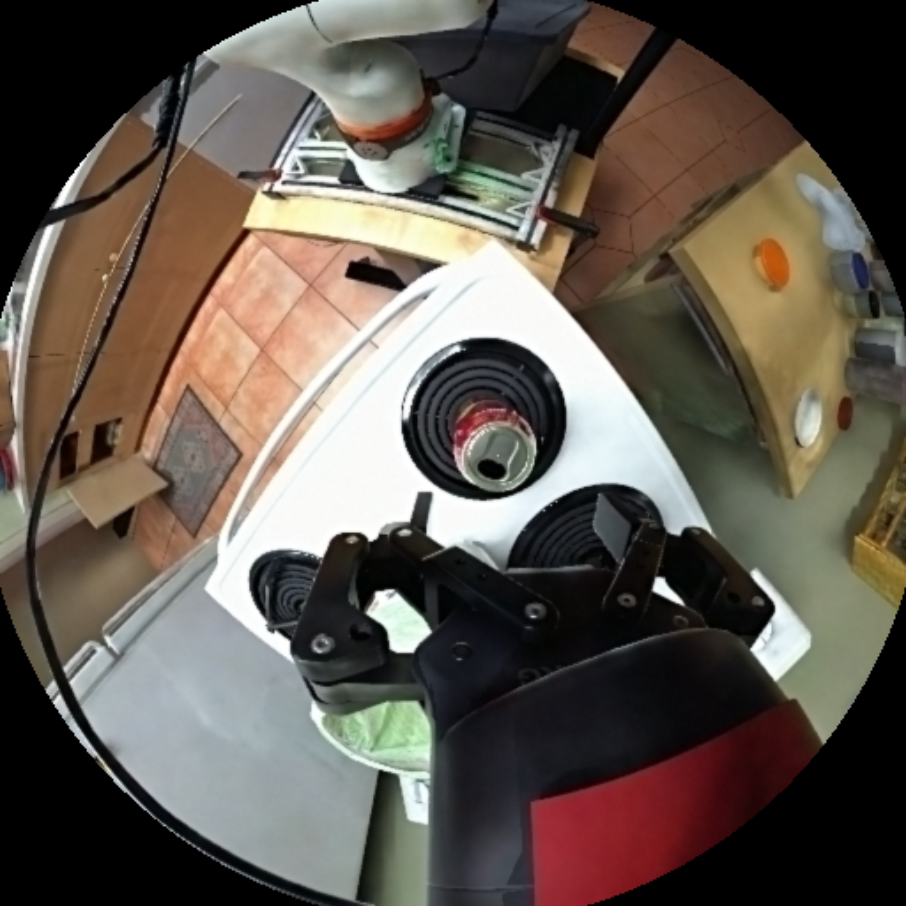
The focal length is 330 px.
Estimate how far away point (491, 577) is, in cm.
8.1
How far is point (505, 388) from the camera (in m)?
0.34
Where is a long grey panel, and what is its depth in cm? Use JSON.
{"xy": [193, 570], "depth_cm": 64.3}
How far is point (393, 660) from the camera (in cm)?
6.8
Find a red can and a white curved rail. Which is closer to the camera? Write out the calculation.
Red can: pixel (492, 422), depth ≈ 23.6 cm
White curved rail: pixel (397, 307), depth ≈ 39.0 cm
Depths: 23.6 < 39.0
Closer: red can
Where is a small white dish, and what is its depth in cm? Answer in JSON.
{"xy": [813, 409], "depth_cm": 32.9}
